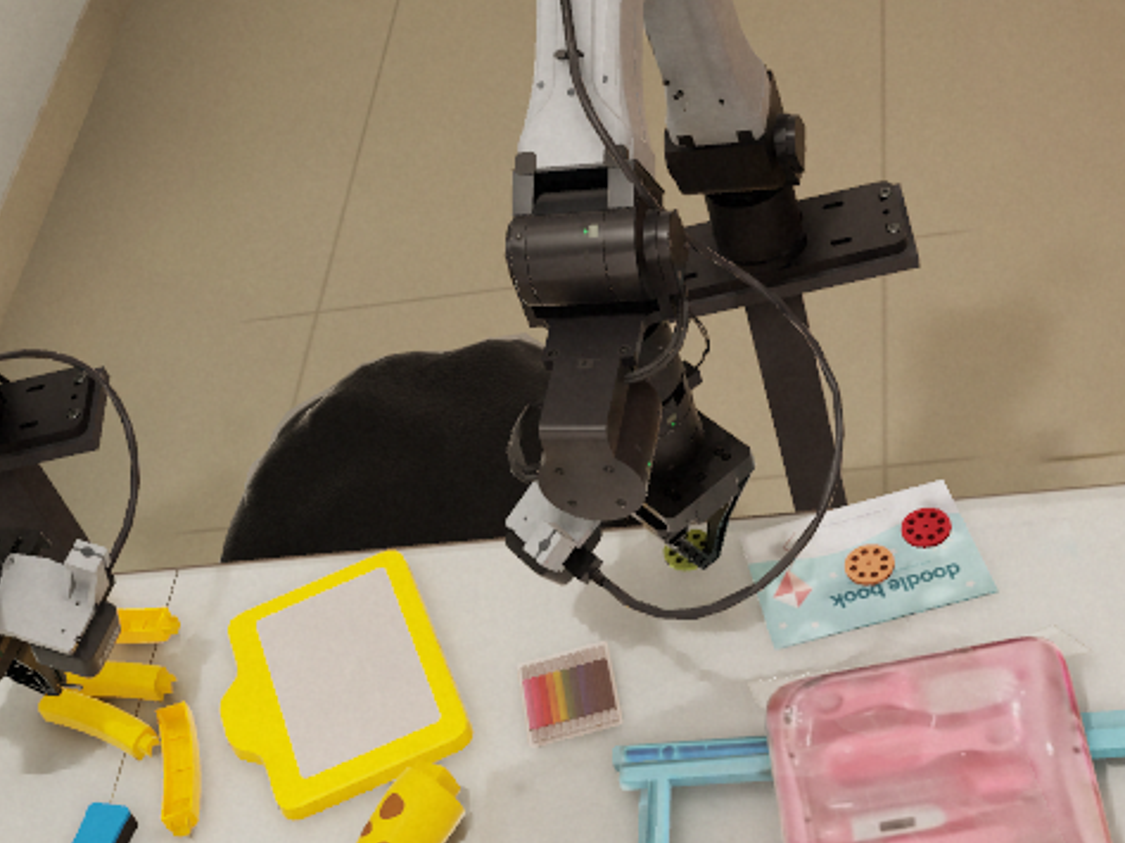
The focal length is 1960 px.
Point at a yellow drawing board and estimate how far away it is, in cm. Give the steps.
Position in the image: (378, 673)
Edges: (225, 735), (440, 643)
Size in the image = sqrt((440 - 225)^2 + (735 - 643)^2) = 234 px
Physical size ≈ 14.7 cm
Distance = focal length * physical size / size in the image = 1960 * 14.7 / 234 = 123.1 cm
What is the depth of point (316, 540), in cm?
162.0
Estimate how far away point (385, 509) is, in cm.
161.9
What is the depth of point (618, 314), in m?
1.013
